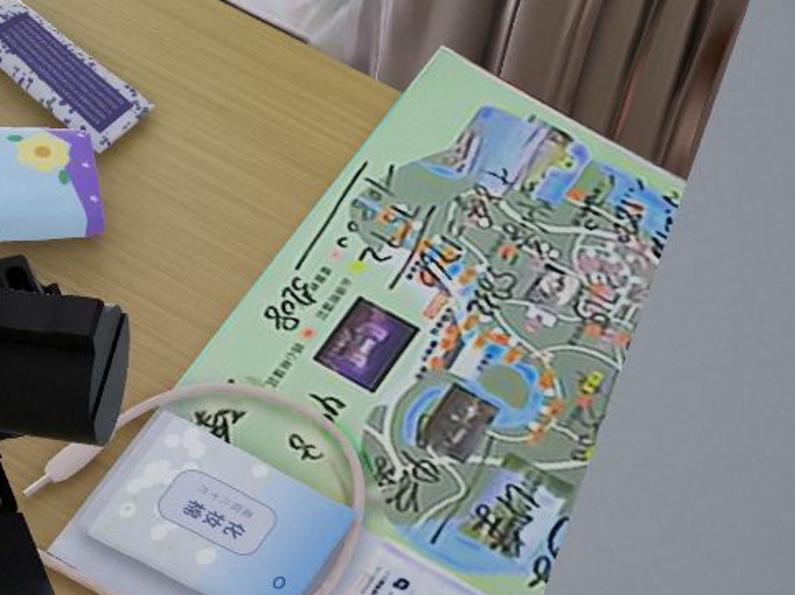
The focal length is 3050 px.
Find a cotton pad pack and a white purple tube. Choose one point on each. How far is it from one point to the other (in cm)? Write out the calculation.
Cotton pad pack: pixel (208, 538), depth ≈ 157.0 cm
White purple tube: pixel (93, 96), depth ≈ 173.9 cm
Difference across the image ≈ 24.6 cm
Depth difference = 173.9 - 157.0 = 16.9 cm
Straight-line distance = √(difference across the image² + depth difference²) = √(24.6² + 16.9²) = 29.8 cm
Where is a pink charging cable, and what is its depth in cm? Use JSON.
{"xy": [357, 468], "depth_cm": 161.1}
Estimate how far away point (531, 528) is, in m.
1.607
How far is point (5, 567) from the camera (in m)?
1.277
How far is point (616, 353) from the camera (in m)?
1.675
